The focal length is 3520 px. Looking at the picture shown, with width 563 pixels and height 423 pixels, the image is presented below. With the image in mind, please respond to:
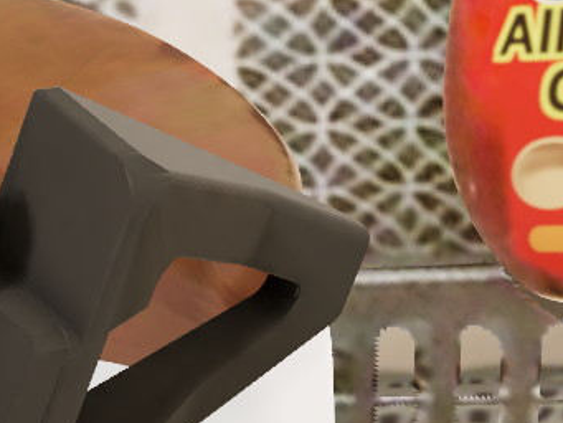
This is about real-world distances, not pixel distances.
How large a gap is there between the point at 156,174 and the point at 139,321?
0.235 feet

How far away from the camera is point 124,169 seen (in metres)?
0.395

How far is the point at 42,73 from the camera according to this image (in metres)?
0.472

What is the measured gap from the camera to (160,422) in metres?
0.442

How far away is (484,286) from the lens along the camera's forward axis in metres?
0.782

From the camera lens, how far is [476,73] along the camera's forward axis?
72.2cm

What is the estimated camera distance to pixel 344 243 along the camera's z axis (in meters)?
0.461

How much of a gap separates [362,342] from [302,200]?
1.123 ft

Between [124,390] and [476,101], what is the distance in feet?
0.953

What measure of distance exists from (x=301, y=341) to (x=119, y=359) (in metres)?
0.025

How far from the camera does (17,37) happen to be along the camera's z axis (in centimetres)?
47.8

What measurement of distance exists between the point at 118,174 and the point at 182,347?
6.1cm

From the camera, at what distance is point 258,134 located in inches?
18.35

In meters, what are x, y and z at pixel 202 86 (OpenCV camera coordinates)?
(-0.011, -0.017, 0.472)

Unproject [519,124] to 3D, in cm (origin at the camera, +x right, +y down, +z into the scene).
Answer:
(4.9, -1.8, 72.1)

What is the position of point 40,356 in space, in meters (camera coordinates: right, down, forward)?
(-0.027, 0.016, 0.399)

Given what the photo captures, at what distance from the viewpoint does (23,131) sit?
1.332 ft
